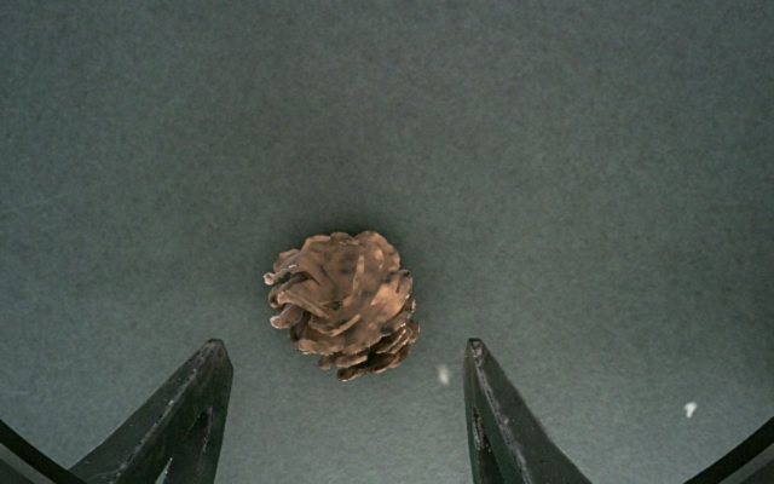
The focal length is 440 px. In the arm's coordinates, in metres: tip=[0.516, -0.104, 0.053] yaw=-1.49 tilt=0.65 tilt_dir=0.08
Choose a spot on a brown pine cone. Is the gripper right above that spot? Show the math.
Brown pine cone: at (345, 312)
Spot straight below the gripper: (348, 348)
Offset right in the picture ≈ -0.001 m
Offset up in the picture ≈ 0.008 m
Picture right, in the arm's axes = (cos(yaw), sin(yaw)) = (cos(-1.49), sin(-1.49)) = (0.081, -0.997)
Picture up, in the arm's axes = (-sin(yaw), cos(yaw)) = (0.997, 0.081)
Move = offset right * picture right + offset up * picture up = -0.001 * (0.081, -0.997) + 0.008 * (0.997, 0.081) = (0.008, 0.002) m
Target = tip + move = (0.516, -0.104) + (0.008, 0.002) = (0.524, -0.102) m
Length of the move = sqrt(0.008^2 + 0.002^2) = 0.008 m
Lined up (within 0.02 m)? 0.008 < 0.02, so yes
